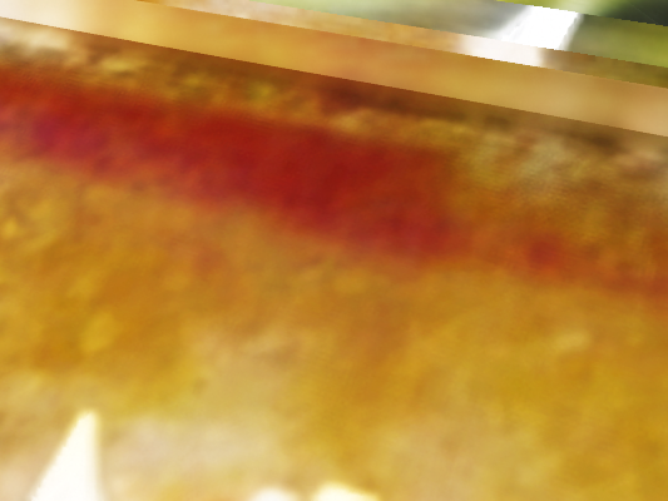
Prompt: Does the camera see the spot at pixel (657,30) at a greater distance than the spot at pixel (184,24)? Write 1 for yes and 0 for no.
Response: 0

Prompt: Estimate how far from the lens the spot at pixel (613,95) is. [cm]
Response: 18.4 cm

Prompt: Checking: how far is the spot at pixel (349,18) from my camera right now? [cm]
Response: 16.3 cm

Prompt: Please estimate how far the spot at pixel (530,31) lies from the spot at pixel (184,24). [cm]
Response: 9.3 cm

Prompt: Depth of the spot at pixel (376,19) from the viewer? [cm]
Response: 16.2 cm

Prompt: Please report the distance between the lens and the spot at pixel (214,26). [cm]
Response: 20.6 cm

